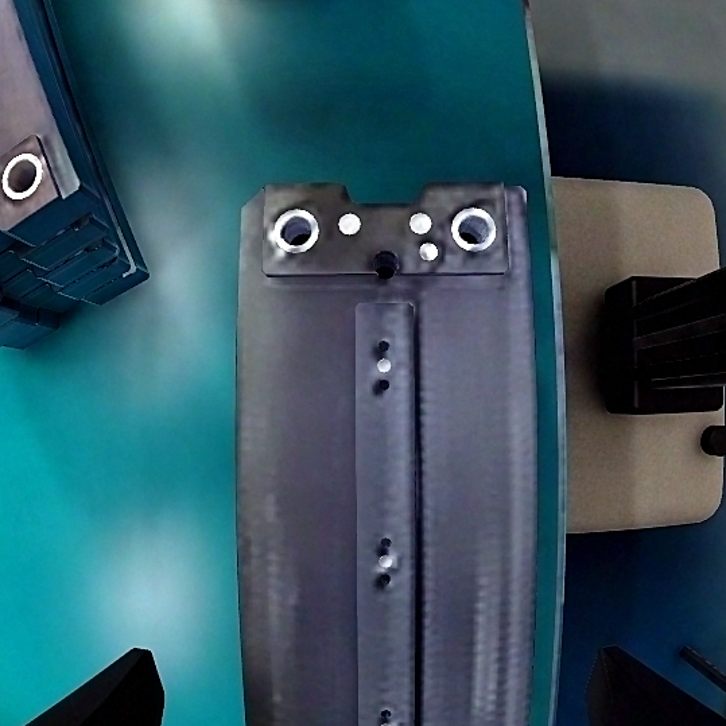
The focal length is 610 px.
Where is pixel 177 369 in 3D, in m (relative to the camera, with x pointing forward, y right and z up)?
(0.171, -0.053, -0.003)

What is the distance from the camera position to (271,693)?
0.10 metres

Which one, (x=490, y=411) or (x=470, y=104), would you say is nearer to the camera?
(x=490, y=411)

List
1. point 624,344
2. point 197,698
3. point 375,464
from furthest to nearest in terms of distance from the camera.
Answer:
point 624,344
point 197,698
point 375,464

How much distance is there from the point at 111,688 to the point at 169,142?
0.15 metres

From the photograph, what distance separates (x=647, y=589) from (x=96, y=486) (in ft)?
3.16

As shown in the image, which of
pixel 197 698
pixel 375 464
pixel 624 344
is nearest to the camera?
pixel 375 464

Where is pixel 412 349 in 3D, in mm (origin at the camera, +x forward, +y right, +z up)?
(104, 8, 2)

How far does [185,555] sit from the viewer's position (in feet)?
0.55

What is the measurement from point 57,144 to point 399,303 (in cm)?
7.8

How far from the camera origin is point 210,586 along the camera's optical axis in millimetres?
167

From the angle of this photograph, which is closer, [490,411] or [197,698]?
[490,411]

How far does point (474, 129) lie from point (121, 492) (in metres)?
0.15

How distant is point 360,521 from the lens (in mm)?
102

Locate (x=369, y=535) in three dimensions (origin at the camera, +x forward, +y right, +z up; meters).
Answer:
(0.102, 0.001, -0.030)

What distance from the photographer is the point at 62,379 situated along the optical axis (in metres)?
0.17

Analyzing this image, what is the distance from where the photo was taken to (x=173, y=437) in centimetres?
16.9

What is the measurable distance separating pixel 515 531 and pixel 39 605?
0.15 m

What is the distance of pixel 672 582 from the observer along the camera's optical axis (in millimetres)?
889

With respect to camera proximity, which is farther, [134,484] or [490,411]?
[134,484]

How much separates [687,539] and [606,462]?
34.0 centimetres

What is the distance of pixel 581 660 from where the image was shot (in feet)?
2.91

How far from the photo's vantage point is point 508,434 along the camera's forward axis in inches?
4.13
